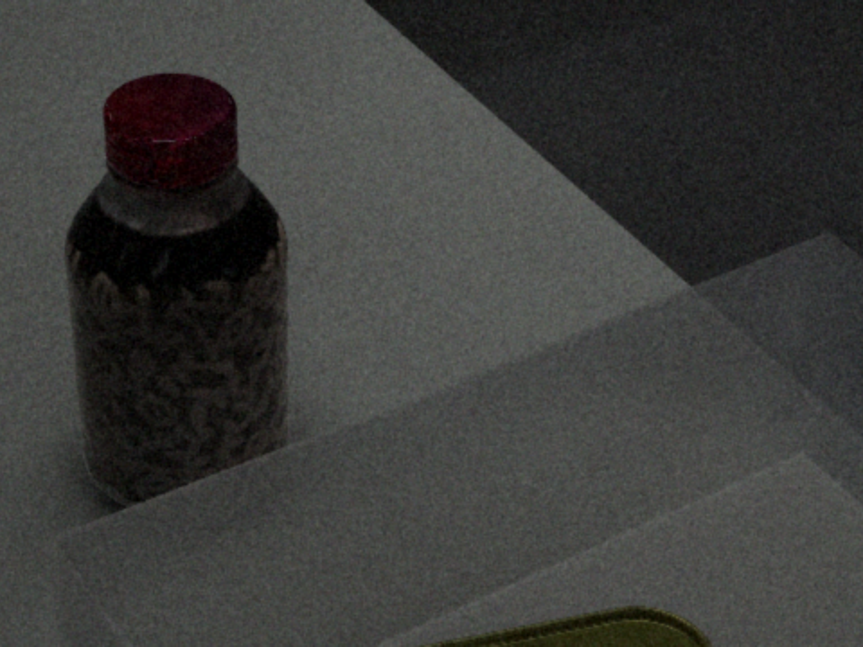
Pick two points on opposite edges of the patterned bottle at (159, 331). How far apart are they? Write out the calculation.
Physical span ~ 6.4 cm
Edges: (71, 335), (289, 326)
Span in the image = sqrt((289 - 71)**2 + (335 - 326)**2) = 218 px
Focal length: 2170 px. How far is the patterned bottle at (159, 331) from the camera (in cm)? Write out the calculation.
Distance = focal length * physical span / span in the image = 2170 * 6.4 / 218 = 63.7 cm
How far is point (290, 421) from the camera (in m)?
0.719
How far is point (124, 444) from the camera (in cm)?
65.6
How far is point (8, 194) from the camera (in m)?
0.809
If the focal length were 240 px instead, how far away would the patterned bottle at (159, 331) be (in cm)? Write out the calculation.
Distance = focal length * physical span / span in the image = 240 * 6.4 / 218 = 7.0 cm
